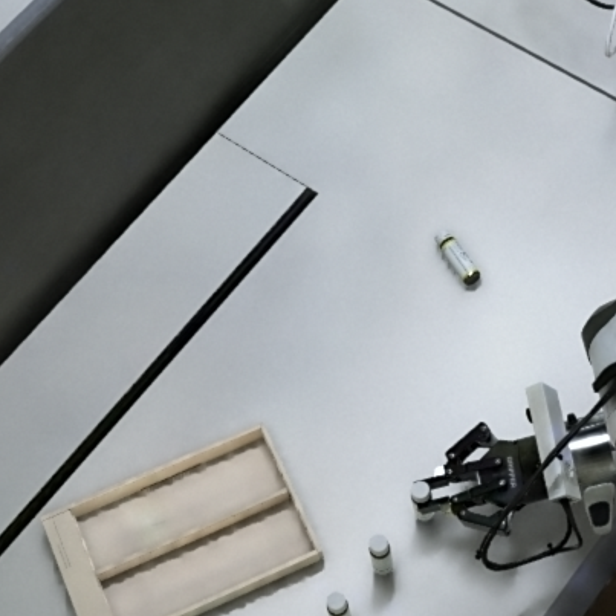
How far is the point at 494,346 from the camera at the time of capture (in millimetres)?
1982

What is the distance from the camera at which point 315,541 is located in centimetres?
185.5

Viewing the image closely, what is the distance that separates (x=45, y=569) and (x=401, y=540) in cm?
42.1

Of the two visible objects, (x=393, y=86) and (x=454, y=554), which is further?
(x=393, y=86)

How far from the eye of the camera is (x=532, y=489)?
1.781 m

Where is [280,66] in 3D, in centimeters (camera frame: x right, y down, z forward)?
(-3.8, -33.2, 222.4)

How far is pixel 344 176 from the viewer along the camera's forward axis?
6.974 ft

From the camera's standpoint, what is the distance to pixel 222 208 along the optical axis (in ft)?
6.957

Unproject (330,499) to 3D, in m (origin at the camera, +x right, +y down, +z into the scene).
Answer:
(0.027, 0.227, 1.908)

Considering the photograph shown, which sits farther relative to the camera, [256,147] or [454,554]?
[256,147]

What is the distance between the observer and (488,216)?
6.800 ft

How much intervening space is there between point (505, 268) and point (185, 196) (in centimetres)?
43.4

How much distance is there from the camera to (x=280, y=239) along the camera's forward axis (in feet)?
6.856

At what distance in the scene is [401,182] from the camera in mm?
2112

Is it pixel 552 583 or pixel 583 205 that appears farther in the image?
pixel 583 205

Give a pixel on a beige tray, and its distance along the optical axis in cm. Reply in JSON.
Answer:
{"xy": [194, 551], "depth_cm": 189.4}

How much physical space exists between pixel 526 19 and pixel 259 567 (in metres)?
0.859

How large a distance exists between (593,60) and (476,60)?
0.522 ft
